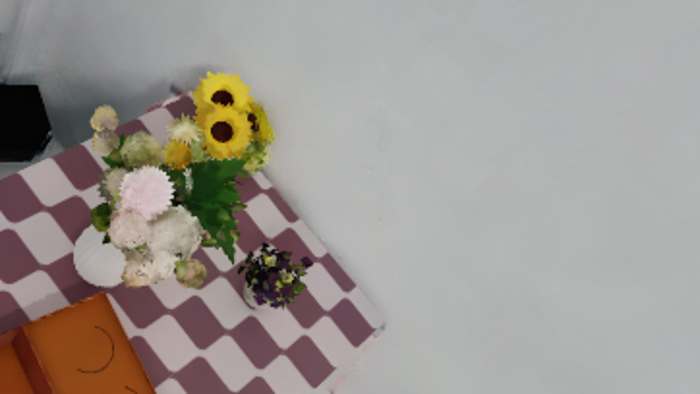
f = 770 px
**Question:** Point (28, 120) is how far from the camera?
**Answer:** Point (28, 120) sits about 164.1cm away.

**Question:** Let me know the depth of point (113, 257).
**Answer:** 119.4cm from the camera.

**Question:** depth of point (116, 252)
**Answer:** Depth: 118.9cm.

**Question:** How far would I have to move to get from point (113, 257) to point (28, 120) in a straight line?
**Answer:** approx 61.9cm

